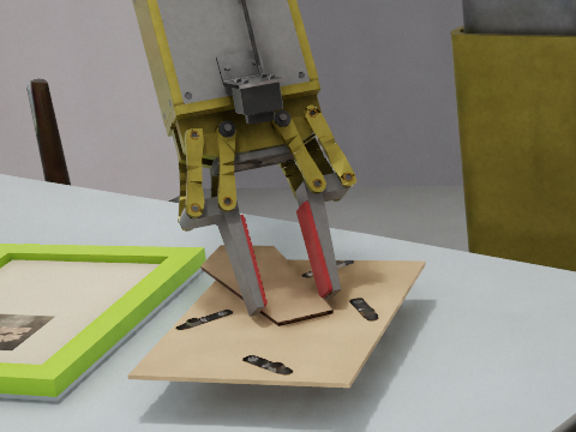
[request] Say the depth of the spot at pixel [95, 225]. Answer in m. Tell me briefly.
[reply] Somewhere near 1.20 metres.
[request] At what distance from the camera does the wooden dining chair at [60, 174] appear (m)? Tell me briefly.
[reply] Roughly 1.88 metres from the viewpoint.
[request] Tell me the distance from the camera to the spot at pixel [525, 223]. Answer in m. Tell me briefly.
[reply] Somewhere near 1.33 metres.
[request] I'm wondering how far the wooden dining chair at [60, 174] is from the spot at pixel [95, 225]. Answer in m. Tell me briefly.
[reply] Roughly 0.70 metres.
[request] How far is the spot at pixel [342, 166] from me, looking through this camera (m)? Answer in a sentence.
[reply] That's 0.92 metres.
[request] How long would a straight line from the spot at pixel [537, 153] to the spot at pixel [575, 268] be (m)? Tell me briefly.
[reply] Approximately 0.11 metres.
